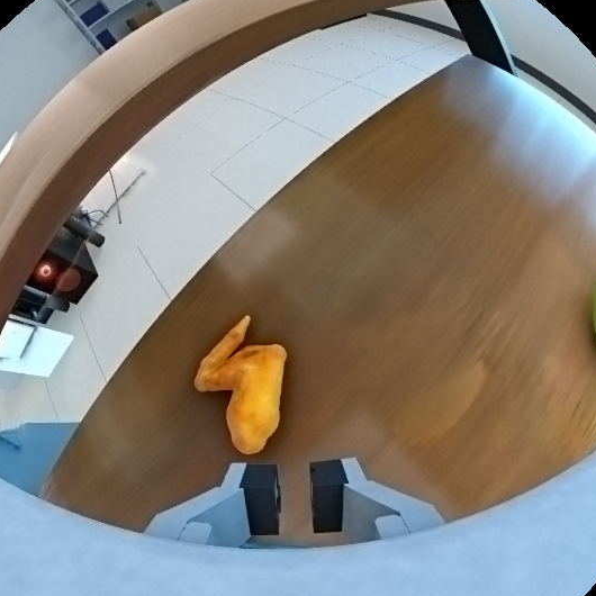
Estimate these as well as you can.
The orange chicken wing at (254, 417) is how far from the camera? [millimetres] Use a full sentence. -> The depth of the orange chicken wing at (254, 417) is 122 mm.
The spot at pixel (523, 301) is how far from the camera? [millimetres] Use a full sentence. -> The depth of the spot at pixel (523, 301) is 134 mm.
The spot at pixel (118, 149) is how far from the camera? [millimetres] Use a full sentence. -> The depth of the spot at pixel (118, 149) is 69 mm.
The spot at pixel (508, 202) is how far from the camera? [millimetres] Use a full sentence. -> The depth of the spot at pixel (508, 202) is 155 mm.
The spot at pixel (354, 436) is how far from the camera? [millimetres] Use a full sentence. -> The depth of the spot at pixel (354, 436) is 133 mm.
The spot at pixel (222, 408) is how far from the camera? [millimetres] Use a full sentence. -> The depth of the spot at pixel (222, 408) is 150 mm.
